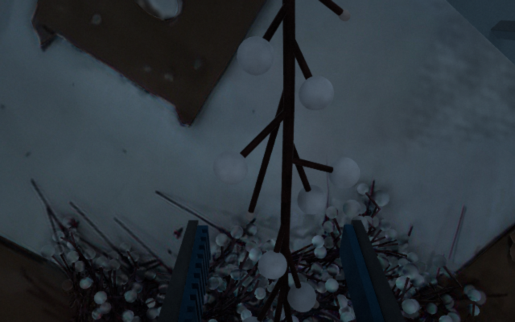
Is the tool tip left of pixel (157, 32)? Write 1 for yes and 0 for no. 0
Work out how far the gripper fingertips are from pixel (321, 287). 22.8 centimeters
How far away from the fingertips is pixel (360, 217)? 18.7 centimeters
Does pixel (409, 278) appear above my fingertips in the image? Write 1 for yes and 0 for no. 0
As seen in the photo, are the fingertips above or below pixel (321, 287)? above
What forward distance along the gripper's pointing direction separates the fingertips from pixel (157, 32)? 19.8 centimeters
